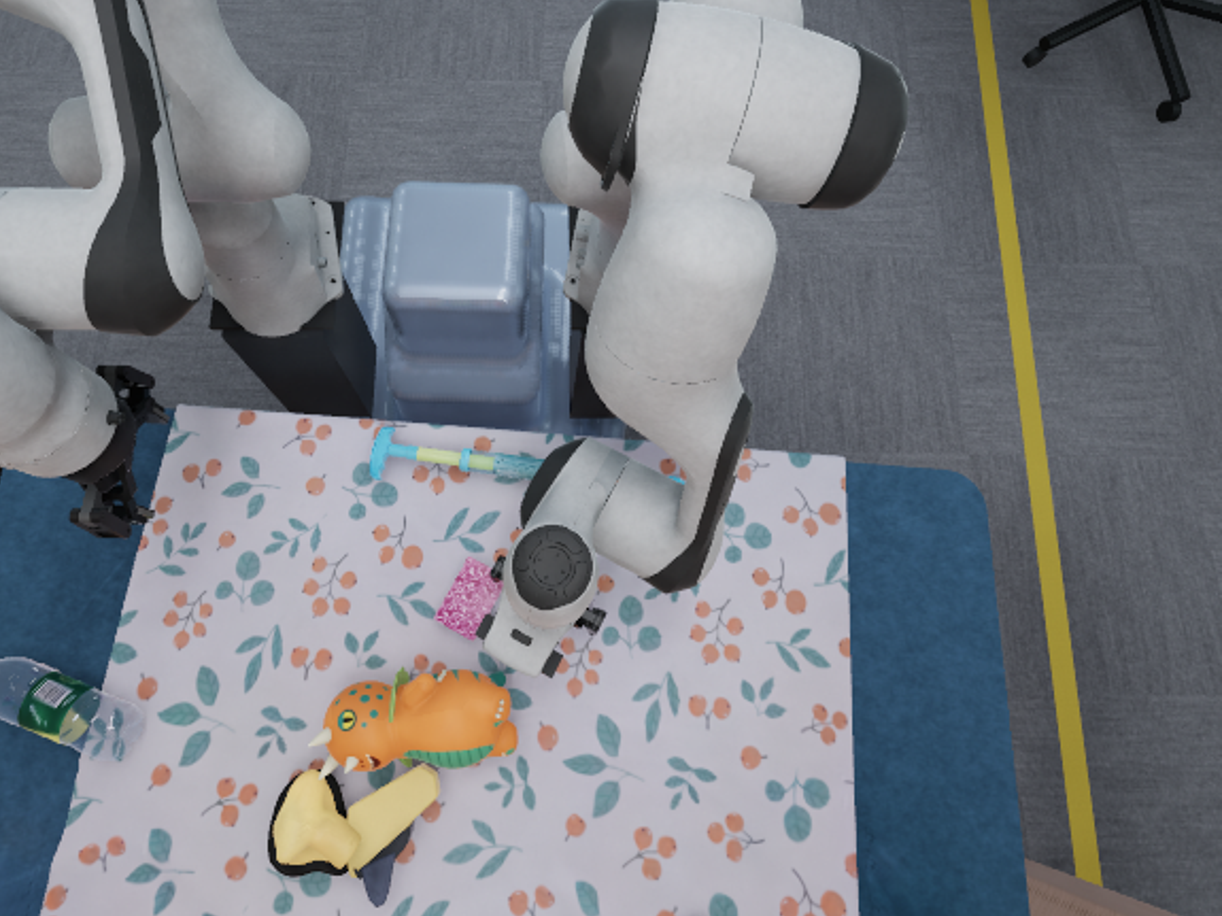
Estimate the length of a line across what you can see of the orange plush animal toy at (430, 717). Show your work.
True span ≈ 20.5 cm
Edge pixels: (323, 726), (509, 712)
Apparent span = √((509 - 323)² + (726 - 712)²) = 187 px
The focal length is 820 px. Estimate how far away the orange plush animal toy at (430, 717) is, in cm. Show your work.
Distance = focal length × true span / apparent span = 820 × 20.5 / 187 = 89.9 cm
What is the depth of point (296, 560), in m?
1.040
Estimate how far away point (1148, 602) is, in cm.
176.7
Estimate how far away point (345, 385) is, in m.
1.336
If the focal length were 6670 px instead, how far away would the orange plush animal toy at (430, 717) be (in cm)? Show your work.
Distance = focal length × true span / apparent span = 6670 × 20.5 / 187 = 731.2 cm
